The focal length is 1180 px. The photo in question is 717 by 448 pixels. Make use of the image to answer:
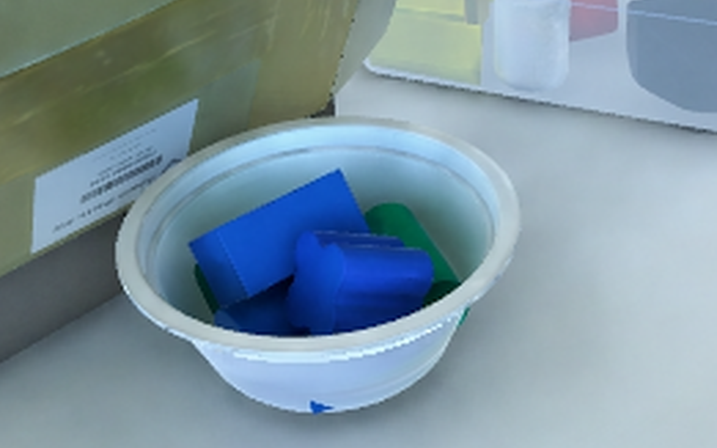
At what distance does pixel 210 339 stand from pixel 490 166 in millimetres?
142

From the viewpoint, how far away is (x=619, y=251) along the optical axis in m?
0.523

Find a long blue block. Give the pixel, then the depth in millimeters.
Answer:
[243, 267], 442 millimeters

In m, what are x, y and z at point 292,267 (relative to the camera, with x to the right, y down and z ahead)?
(-0.025, 0.017, 0.452)

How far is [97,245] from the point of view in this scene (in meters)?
0.502

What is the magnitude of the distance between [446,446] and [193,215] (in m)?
0.145

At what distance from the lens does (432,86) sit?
65.8 centimetres

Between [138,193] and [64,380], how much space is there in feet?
0.272

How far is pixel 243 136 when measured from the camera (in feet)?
1.678

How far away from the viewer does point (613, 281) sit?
50.6 centimetres

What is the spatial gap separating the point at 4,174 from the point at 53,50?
0.055m

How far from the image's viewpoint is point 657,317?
0.485 meters

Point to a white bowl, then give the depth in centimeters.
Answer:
(468,215), 47.9 centimeters

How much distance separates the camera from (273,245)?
45.0 centimetres

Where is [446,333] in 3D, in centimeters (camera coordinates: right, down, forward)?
(3.3, 4.1, 44.0)

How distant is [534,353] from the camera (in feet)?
1.551

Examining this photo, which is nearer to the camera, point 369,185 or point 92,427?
point 92,427
